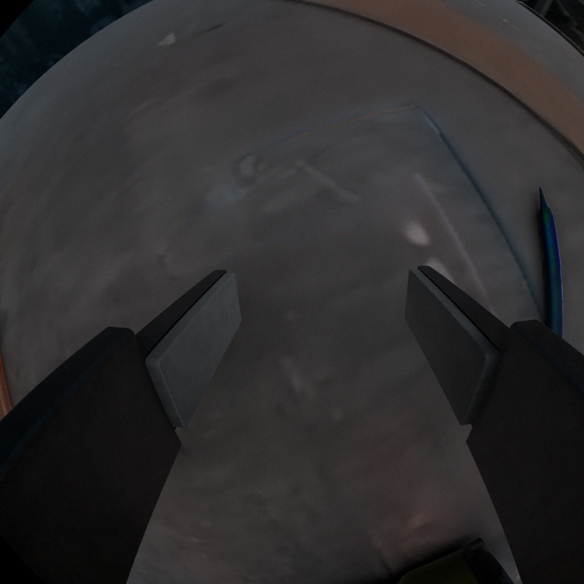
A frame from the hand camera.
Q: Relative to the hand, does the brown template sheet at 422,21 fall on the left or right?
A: My answer: right.
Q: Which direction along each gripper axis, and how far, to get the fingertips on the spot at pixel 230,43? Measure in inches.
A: You'd move 3.7 inches to the left, 7.6 inches up and 7.4 inches forward.
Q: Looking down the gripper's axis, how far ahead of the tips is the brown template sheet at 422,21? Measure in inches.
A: About 8.2 inches.
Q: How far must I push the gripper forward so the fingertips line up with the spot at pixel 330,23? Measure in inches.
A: Something like 8.0 inches.
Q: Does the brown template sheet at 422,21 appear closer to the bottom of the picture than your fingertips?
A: No.
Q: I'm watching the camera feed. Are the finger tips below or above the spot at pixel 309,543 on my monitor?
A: In the frame, the finger tips are above the spot at pixel 309,543.
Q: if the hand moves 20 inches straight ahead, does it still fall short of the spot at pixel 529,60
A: no
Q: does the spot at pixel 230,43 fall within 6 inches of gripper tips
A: no
